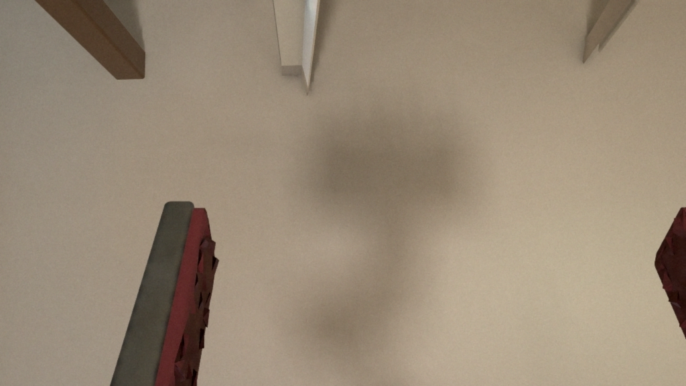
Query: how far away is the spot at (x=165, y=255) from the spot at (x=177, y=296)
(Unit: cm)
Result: 0.9 centimeters.
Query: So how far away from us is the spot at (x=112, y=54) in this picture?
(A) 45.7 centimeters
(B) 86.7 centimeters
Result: (B)
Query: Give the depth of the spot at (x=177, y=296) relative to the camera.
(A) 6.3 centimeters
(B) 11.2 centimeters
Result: (B)
